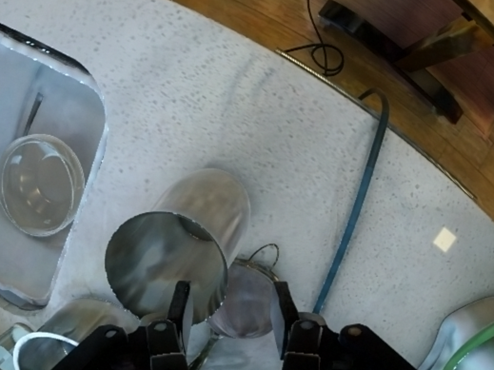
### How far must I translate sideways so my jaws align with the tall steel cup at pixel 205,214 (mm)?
16 mm to the left

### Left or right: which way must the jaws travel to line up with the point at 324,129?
Right

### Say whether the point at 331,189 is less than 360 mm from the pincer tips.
Yes

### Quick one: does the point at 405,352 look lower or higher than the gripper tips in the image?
Lower

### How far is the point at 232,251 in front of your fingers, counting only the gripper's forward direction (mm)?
72 mm

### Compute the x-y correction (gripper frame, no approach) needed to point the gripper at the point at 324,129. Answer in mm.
93 mm to the right; 75 mm up

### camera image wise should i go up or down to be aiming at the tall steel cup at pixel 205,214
Up

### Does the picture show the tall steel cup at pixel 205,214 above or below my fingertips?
Above

